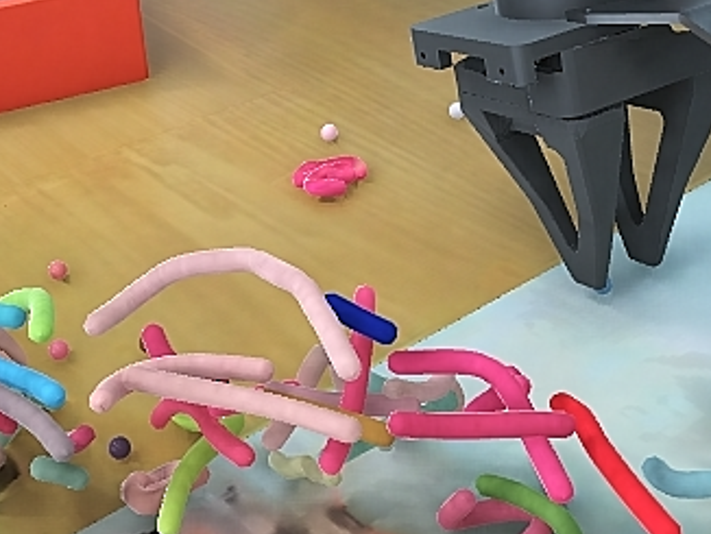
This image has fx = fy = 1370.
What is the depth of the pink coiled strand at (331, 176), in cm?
57.1
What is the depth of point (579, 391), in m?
0.444
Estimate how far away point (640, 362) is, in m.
0.454
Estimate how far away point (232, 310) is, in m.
0.501
